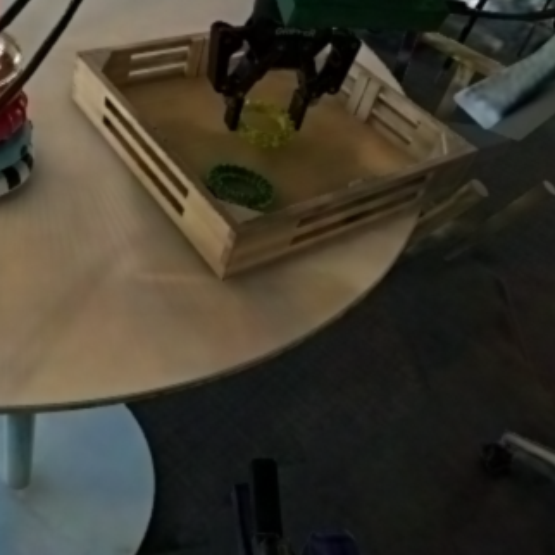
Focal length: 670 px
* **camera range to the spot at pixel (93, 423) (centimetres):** 156.8
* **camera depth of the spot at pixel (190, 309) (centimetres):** 51.6
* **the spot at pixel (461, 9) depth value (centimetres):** 54.0
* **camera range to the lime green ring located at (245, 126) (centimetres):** 63.6
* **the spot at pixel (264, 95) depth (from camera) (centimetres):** 75.1
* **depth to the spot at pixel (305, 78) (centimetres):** 61.9
